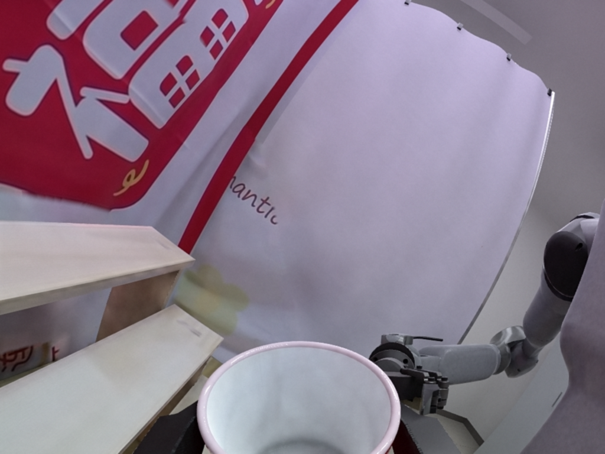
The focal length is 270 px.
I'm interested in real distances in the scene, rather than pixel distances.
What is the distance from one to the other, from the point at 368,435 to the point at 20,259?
7.98 inches

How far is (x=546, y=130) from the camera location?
534 millimetres

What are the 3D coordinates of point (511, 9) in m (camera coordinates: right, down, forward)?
(1.164, -1.210, 0.841)

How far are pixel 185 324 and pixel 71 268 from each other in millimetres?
152

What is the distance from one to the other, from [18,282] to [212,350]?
0.190m

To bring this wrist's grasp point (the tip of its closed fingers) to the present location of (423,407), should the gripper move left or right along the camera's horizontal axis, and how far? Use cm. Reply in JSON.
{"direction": "right", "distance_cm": 8.0}

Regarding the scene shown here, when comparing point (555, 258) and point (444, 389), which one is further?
point (555, 258)

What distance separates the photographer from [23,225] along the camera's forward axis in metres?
0.108

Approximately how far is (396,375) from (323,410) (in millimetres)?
128

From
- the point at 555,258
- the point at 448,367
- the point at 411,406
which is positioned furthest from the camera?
the point at 448,367

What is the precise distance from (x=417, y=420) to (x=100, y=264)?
0.194 meters

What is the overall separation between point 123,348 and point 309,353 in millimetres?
147

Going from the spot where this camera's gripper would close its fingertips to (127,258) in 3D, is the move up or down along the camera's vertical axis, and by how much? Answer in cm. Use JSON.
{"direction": "up", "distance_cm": 5.5}

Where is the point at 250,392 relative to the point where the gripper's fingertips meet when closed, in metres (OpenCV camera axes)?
(-0.025, 0.006, 0.009)

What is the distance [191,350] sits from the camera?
21.5cm

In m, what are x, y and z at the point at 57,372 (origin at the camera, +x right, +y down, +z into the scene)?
(-0.147, 0.087, 0.098)

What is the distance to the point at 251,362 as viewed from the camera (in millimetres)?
118

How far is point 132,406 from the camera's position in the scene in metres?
0.119

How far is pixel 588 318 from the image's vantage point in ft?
0.467

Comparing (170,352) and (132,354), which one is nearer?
(132,354)

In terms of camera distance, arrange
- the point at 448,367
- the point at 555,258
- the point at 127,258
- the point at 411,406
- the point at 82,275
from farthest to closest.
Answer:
the point at 448,367 → the point at 555,258 → the point at 411,406 → the point at 127,258 → the point at 82,275

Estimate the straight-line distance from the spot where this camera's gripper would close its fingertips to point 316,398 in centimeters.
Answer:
2.9

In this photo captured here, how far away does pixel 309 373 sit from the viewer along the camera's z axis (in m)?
0.129

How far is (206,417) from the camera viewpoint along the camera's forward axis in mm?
78

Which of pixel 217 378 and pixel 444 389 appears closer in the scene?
pixel 217 378

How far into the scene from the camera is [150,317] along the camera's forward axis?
221 millimetres

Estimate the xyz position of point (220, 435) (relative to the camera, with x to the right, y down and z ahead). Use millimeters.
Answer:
(-37, 93, 92)
